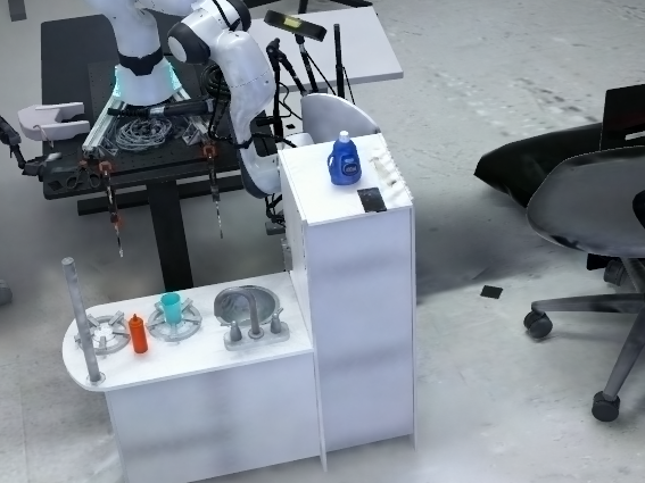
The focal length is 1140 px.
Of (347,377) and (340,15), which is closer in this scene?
(347,377)

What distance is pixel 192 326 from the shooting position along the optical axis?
9.151ft

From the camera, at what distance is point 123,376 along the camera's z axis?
268.1 cm

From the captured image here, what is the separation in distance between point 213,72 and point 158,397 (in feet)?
3.315

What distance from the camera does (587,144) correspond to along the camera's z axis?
3812 millimetres

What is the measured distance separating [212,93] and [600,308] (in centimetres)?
126.3

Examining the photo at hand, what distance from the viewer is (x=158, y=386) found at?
270.0 centimetres

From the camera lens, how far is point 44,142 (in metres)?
3.044

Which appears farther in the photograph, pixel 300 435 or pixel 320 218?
pixel 300 435

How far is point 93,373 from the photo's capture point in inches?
104.35

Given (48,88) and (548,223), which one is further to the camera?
(48,88)

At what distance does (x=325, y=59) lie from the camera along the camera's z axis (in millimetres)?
3444

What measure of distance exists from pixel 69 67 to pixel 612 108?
1.668m

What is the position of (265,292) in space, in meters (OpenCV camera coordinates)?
(-0.144, 0.130, 2.895)

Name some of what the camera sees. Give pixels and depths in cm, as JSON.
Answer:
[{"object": "white forked bracket", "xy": [64, 131], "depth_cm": 303.2}, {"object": "blue bottle", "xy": [339, 167], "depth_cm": 255.2}, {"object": "coiled grey cable", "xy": [156, 136], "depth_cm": 296.8}]

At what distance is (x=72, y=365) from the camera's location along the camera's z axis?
2.721m

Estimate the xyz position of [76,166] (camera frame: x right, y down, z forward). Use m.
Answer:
(-0.629, -0.193, 2.935)

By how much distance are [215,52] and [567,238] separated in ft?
3.369
